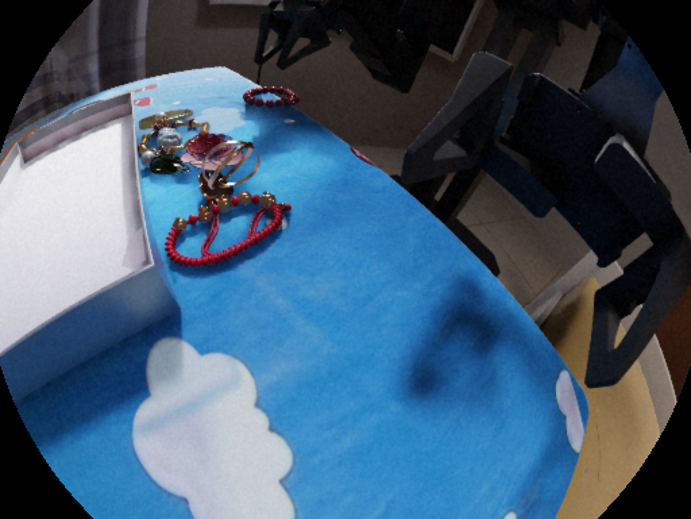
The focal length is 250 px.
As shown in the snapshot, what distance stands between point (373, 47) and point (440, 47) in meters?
1.473

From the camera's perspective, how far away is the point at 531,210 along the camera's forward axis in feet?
0.370

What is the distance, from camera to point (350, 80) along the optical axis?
4.079 ft

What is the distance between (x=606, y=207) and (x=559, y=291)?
116.7 cm

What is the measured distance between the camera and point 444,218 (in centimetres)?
64.1

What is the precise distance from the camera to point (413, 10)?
330 mm

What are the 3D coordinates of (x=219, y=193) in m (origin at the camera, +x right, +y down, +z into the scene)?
(-0.079, -0.041, 0.138)

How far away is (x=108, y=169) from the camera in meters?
0.128

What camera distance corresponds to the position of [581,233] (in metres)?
0.103

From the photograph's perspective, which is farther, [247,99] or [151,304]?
[247,99]

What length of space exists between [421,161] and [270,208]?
9.5 cm

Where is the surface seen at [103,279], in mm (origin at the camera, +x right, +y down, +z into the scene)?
(-123, 10, 83)

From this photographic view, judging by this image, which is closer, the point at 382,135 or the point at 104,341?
the point at 104,341

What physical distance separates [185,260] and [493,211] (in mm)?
2043

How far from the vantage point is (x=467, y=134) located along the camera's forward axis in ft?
0.354

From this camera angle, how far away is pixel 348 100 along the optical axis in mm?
1362

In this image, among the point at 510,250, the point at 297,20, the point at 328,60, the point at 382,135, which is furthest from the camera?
the point at 382,135
